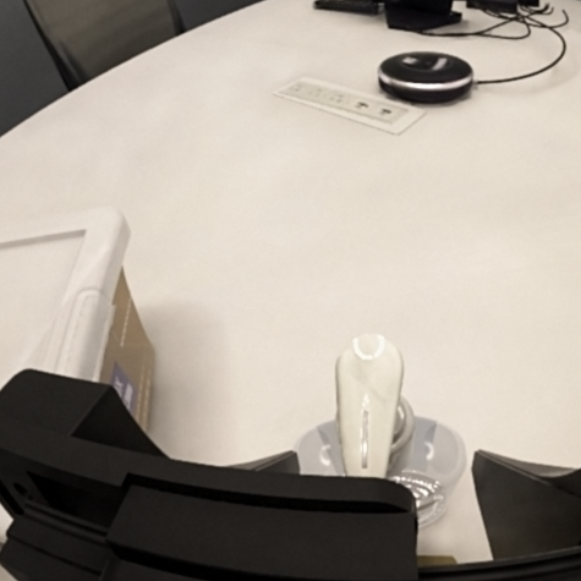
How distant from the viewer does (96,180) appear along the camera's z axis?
0.530 metres

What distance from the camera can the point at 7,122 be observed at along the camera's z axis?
1485mm

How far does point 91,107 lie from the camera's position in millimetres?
700

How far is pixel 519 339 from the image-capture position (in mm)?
293

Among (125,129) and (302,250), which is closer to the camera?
(302,250)

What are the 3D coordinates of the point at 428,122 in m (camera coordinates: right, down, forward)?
(0.164, -0.203, 0.494)

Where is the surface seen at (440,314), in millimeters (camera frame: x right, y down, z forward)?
(112, 20, 321)

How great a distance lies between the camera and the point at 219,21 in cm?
93.0

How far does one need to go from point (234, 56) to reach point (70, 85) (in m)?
0.581

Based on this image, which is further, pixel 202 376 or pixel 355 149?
pixel 355 149

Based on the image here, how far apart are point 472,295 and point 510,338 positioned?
48 millimetres

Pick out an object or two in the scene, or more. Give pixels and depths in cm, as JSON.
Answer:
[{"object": "black round conference puck", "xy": [414, 82], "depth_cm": 50.6}]

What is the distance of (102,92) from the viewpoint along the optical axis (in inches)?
29.09

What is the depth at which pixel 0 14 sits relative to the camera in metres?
1.224

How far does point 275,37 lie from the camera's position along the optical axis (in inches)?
30.75

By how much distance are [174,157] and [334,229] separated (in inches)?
9.95

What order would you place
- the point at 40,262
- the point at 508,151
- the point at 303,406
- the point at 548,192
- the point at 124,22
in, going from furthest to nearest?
the point at 124,22, the point at 508,151, the point at 548,192, the point at 303,406, the point at 40,262

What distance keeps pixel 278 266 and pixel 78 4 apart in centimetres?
116.2
